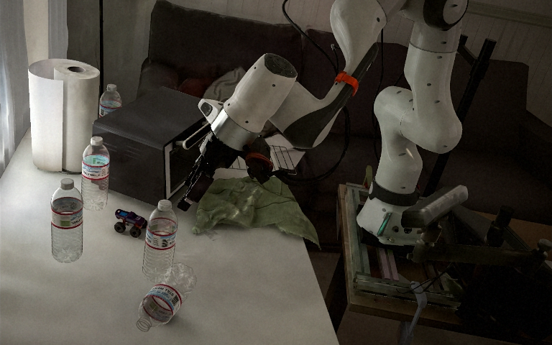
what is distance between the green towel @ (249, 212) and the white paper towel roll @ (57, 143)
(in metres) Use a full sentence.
The green towel @ (249, 212) and the white paper towel roll @ (57, 143) sit about 0.55 m from each other.
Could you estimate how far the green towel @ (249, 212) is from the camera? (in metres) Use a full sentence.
The estimated depth of the green towel @ (249, 212) from the camera is 1.43 m.
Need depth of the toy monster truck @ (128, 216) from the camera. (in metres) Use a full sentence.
The depth of the toy monster truck @ (128, 216) is 1.28 m.
